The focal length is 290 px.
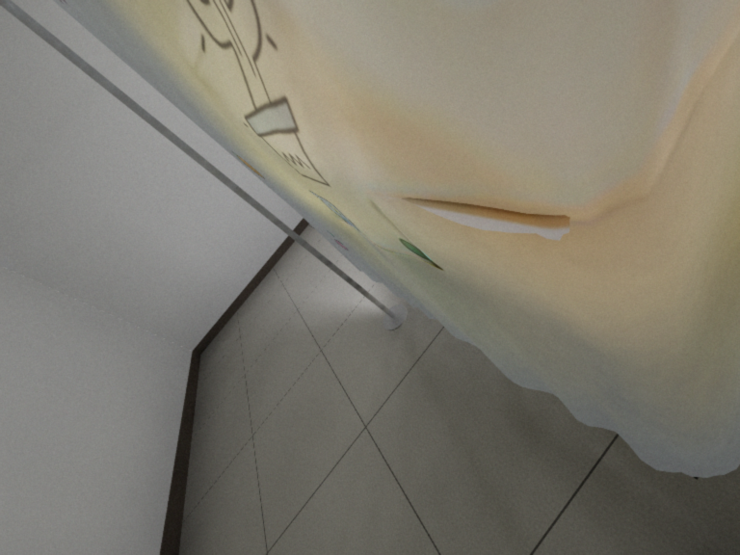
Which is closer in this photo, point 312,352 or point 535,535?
point 535,535

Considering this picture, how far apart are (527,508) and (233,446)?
1592 mm

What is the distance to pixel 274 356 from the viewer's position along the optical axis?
79.20 inches

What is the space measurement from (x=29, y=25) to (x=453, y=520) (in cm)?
159.6

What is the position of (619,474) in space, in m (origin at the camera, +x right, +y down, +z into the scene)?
(0.540, 0.427, 0.639)

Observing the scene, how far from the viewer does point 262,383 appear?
6.249 feet

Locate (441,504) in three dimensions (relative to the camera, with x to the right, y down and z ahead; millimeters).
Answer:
(202, 640, 831)

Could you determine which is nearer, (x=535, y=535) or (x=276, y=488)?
(x=535, y=535)

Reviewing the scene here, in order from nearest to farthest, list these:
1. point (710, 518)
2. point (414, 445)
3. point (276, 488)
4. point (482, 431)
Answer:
point (710, 518)
point (482, 431)
point (414, 445)
point (276, 488)

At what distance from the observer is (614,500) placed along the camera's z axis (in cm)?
62.2

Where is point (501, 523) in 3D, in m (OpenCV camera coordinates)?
(0.322, 0.603, 0.722)

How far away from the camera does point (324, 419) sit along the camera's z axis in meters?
1.337

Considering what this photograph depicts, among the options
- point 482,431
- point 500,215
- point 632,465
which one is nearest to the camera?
point 500,215

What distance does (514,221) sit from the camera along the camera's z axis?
0.412ft

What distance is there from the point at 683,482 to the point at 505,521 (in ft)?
1.222

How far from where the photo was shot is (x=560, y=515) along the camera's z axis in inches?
26.09

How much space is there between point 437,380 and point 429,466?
0.271 metres

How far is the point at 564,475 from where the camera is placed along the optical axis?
0.696 meters

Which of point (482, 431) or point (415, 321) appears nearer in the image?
point (482, 431)

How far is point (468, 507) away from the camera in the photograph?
0.785 metres

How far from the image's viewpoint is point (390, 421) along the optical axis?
1098 millimetres

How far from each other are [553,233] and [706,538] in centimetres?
82.4

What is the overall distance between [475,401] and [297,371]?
3.598 ft
